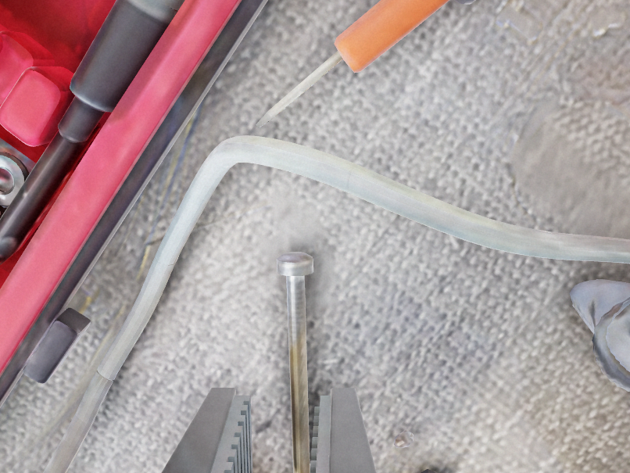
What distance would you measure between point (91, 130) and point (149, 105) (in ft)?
0.041

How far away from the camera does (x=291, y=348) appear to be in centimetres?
15.9

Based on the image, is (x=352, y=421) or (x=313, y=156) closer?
(x=313, y=156)

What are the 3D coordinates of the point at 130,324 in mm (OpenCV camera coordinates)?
(-37, 18, 160)

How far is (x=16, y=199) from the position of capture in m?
0.143

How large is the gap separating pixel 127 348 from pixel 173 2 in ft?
0.228

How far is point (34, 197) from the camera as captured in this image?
0.469 ft

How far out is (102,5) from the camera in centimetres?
14.7

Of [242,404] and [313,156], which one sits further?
[242,404]

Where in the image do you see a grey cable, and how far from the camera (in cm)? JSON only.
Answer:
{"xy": [266, 150], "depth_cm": 11.2}

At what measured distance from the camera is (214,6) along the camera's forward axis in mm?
131

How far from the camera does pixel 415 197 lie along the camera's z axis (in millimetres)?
103

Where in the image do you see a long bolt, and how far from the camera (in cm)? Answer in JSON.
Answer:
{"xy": [299, 385], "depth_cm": 16.1}

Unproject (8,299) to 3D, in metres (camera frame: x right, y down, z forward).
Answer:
(-0.055, 0.011, 0.145)

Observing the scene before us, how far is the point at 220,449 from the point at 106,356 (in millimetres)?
43

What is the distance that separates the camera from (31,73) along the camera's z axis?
0.136 meters

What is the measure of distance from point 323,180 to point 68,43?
0.226 ft

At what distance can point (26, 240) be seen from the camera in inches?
6.18
